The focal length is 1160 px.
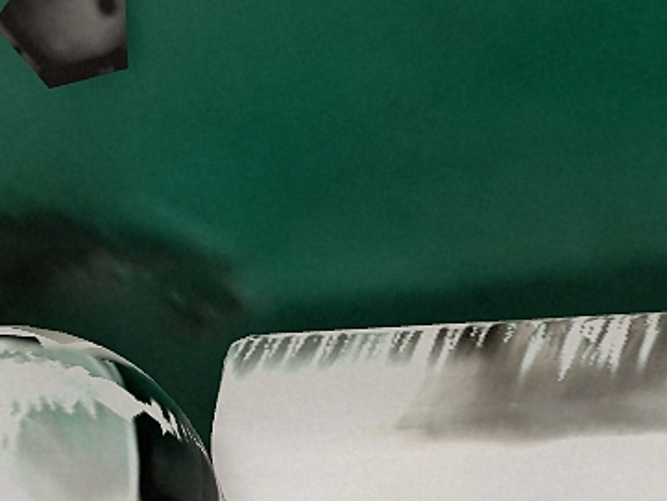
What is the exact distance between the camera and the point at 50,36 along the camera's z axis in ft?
0.494

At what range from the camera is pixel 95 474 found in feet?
0.463

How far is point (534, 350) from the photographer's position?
0.170m

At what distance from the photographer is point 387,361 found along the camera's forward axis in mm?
171

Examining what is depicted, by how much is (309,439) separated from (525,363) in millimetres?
33

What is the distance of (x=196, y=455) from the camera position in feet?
0.521

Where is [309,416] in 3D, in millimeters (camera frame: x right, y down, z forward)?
(-3, 23, 164)

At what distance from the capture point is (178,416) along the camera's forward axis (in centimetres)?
16.1

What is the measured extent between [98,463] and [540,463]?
0.060m

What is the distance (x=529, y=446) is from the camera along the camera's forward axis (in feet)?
0.521

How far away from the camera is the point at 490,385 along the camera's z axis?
0.541ft

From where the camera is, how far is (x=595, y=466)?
0.160 m

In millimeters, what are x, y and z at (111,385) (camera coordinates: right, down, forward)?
(-29, 18, 153)

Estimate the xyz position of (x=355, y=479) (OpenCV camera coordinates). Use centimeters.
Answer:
(0.3, 3.2, 16.3)
